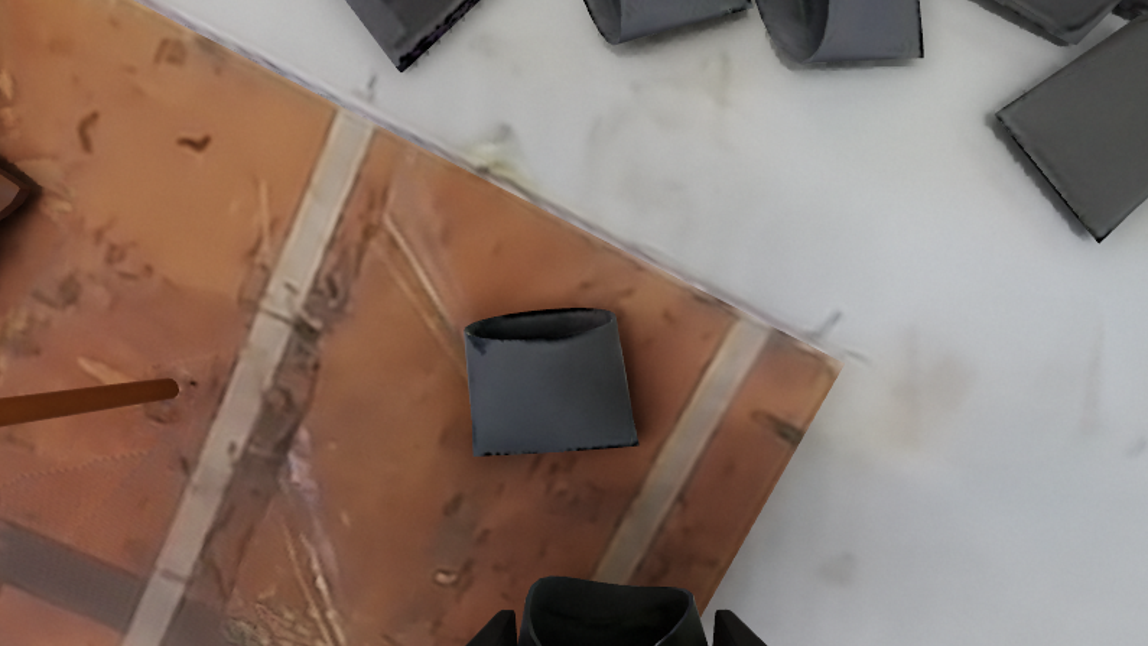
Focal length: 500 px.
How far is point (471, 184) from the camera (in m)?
0.123
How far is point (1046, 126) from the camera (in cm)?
12.3
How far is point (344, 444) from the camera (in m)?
0.131
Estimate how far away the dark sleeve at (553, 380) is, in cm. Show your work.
Physical span ~ 3.7 cm
Edges: (468, 387), (626, 375)
Apparent span = sqrt((626 - 468)**2 + (387 - 375)**2) = 158 px
Depth = focal length * physical span / apparent span = 500 * 3.7 / 158 = 11.7 cm
